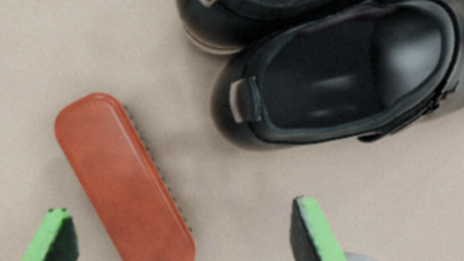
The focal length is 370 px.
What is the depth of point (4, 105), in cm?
28.7
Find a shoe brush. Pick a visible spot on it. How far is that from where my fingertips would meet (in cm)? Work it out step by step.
Where the fingertips would meet: pixel (184, 205), depth ≈ 15.4 cm
Shoe brush: pixel (147, 207), depth ≈ 24.8 cm
Forward = object depth - fingertip depth = 24.8 - 15.4 = 9.4 cm
Right of the fingertips ≈ -2.7 cm
Down from the fingertips ≈ 2.2 cm
Distance = √(forward² + right² + down²) = √(9.4² + (-2.7)² + 2.2²) = 10.0 cm
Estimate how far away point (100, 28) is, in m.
0.287
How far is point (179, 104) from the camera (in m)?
0.288
